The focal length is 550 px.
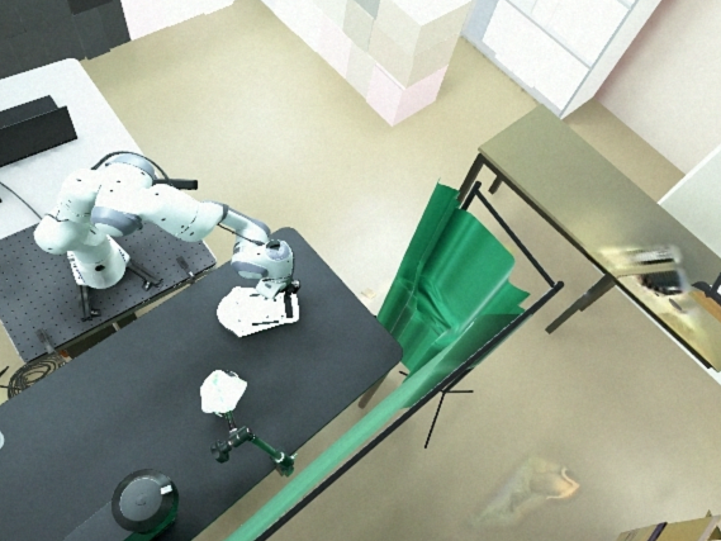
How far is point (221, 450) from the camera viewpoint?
62.26 inches

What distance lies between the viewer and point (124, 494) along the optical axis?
1402 millimetres

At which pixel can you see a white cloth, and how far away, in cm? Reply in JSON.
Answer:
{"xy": [228, 390], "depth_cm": 168.1}

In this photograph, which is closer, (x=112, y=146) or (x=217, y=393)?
(x=217, y=393)

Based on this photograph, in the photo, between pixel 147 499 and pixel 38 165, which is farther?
pixel 38 165

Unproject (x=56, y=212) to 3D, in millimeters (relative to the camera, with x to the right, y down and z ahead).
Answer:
(-863, -165, 1598)

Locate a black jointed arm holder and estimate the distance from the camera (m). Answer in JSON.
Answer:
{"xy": [216, 447], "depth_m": 1.571}

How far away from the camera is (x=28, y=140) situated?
2.069 meters

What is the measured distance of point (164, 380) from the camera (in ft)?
6.057

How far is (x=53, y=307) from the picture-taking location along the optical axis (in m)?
1.896

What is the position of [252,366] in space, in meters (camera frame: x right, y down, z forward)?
(-0.371, 0.330, 1.911)

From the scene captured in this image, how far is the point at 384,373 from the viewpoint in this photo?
1.971 metres

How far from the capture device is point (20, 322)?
185.6cm

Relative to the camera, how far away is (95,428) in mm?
1748

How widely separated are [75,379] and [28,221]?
64.5 centimetres

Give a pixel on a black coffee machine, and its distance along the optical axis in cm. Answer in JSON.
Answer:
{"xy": [141, 496], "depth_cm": 140.4}

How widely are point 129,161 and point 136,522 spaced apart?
89.5 cm

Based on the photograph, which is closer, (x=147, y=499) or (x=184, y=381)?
(x=147, y=499)

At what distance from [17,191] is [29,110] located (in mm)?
380

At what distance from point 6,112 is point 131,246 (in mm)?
794
